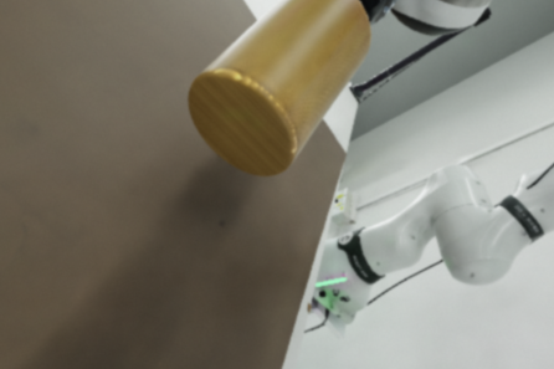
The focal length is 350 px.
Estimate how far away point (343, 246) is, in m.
0.785
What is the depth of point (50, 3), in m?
0.440
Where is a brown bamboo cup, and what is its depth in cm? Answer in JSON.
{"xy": [256, 96], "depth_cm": 19.6}
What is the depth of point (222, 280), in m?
0.488
